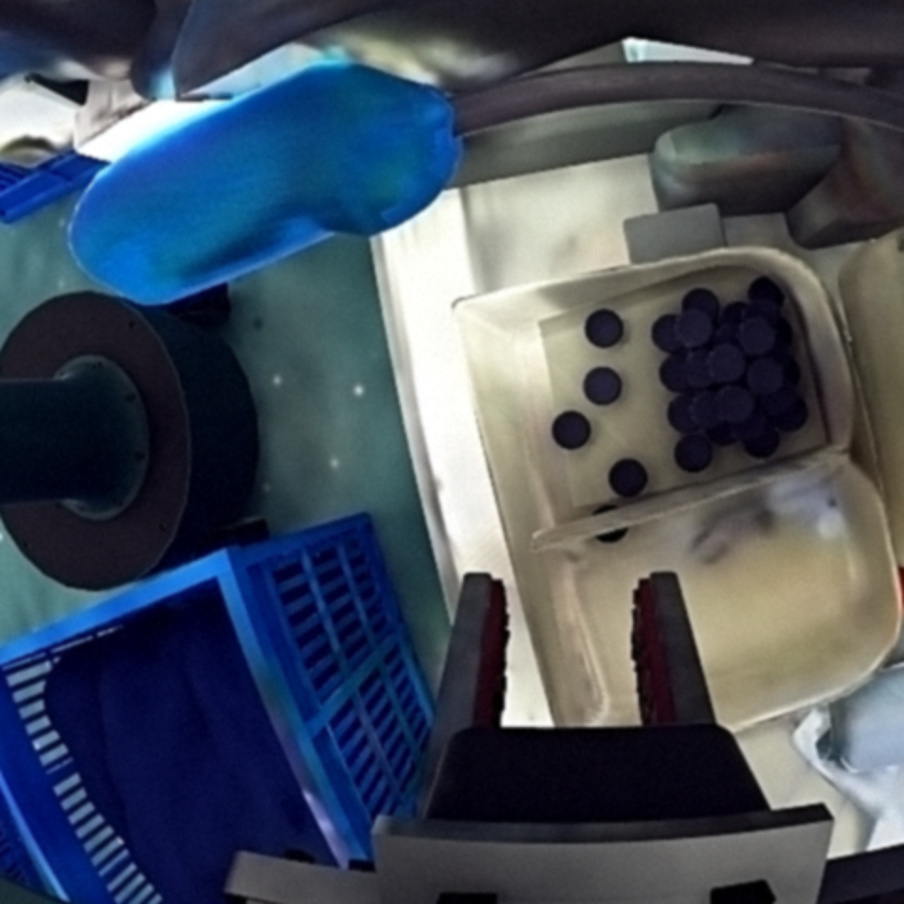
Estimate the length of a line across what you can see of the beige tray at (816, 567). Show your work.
True span ~ 13.6 cm
Opposite edges: (501, 520), (869, 428)
Span in the image = sqrt((869 - 501)**2 + (520 - 428)**2) = 379 px
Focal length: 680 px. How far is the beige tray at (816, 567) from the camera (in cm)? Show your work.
Distance = focal length * true span / span in the image = 680 * 13.6 / 379 = 24.4 cm
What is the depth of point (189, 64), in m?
0.071
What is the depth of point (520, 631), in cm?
33.9
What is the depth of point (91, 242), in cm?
10.4
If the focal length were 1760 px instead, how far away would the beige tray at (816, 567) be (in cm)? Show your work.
Distance = focal length * true span / span in the image = 1760 * 13.6 / 379 = 63.2 cm
